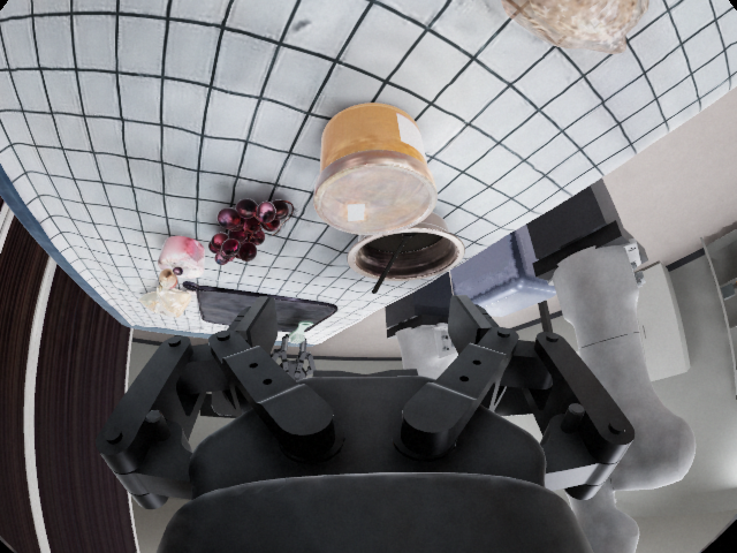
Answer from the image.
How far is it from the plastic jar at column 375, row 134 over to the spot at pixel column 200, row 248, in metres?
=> Just about 0.296 metres.
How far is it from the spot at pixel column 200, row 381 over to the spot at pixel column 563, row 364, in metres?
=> Just about 0.124 metres.
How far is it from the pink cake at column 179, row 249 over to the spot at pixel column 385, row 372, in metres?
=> Just about 0.354 metres.
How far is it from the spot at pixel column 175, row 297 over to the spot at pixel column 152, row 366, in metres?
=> Just about 0.516 metres.
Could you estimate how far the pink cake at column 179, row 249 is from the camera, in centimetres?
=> It's about 34.1 centimetres away.
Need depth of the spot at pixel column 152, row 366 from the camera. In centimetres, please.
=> The depth is 8.1 centimetres.
